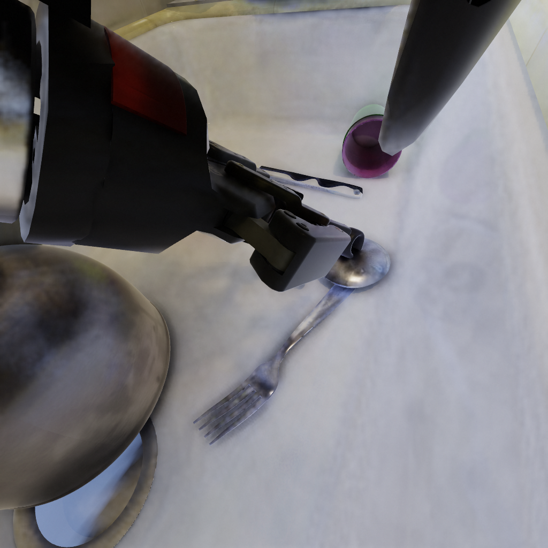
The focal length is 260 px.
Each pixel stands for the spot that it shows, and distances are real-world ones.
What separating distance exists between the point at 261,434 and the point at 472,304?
0.179 metres

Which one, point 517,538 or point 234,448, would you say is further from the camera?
point 234,448

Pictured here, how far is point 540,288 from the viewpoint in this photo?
9.2cm

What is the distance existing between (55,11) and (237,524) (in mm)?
267

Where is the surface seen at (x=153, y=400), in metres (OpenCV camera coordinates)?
(-0.104, 0.109, 0.228)

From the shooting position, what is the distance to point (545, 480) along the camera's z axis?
0.214 ft

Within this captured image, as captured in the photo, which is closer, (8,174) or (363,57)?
(8,174)

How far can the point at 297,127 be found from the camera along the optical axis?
1.597ft

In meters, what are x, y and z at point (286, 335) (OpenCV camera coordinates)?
(0.012, 0.061, 0.259)

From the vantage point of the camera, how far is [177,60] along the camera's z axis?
465 mm

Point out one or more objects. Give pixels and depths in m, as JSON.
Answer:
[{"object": "steel fork", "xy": [268, 380], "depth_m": 0.233}]

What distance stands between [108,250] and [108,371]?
0.237 m

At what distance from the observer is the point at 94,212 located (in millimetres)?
80

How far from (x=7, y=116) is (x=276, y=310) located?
23.7 cm

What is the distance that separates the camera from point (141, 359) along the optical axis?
0.687ft

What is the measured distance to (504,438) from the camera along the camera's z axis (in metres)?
0.079

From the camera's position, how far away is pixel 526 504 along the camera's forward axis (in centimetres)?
6.6
